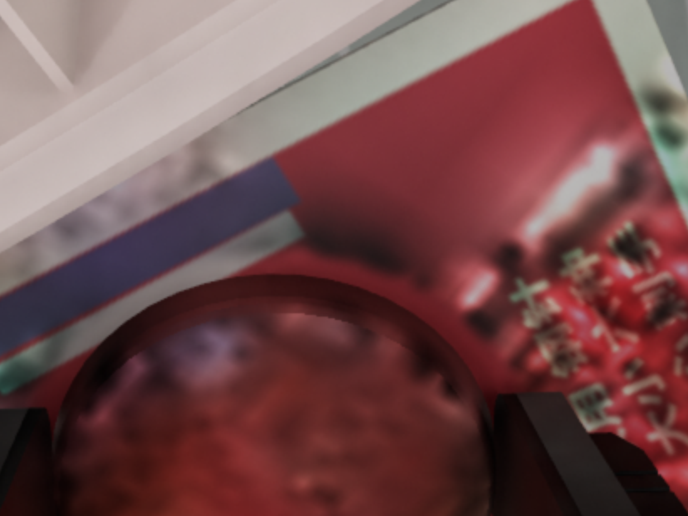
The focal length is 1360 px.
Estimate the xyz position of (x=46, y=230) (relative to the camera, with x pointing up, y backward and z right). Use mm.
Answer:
(3, -143, -32)

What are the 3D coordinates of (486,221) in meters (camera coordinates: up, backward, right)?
(0.004, -0.146, 0.015)

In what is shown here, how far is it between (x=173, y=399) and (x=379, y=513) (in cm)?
2.8

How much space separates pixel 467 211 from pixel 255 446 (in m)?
0.034

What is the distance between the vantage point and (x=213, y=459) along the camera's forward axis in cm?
14.9

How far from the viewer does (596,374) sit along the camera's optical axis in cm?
15.6

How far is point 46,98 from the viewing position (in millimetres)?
96

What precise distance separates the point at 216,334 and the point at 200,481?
19 mm

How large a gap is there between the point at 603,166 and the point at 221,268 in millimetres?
42

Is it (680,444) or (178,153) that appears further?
(680,444)

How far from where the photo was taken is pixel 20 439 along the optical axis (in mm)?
139

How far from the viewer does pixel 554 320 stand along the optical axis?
0.499 feet

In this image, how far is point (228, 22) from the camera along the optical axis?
90mm

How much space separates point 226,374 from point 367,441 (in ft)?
0.058

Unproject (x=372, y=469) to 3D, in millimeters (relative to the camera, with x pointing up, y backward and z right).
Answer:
(-24, -151, 3)

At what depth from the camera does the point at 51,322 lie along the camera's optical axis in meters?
0.148

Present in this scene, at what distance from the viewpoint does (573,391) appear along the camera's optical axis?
0.513ft

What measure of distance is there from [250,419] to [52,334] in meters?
0.024

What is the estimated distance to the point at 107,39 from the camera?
0.098 m
